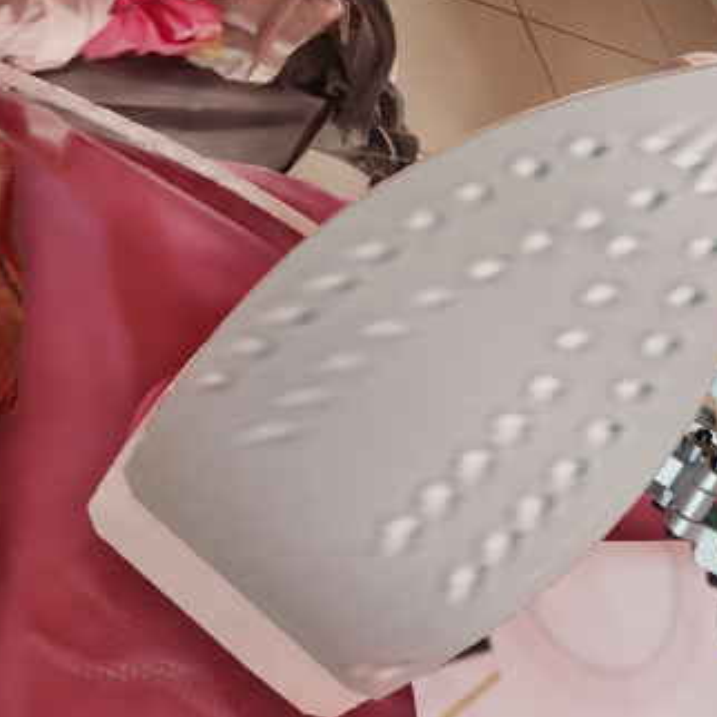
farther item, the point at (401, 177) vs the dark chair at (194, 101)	The dark chair at (194, 101).
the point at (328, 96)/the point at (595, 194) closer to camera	The point at (595, 194).
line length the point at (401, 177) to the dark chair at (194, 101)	60.0 cm.
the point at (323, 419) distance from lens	29.8 cm.
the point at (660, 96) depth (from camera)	24.7 cm.
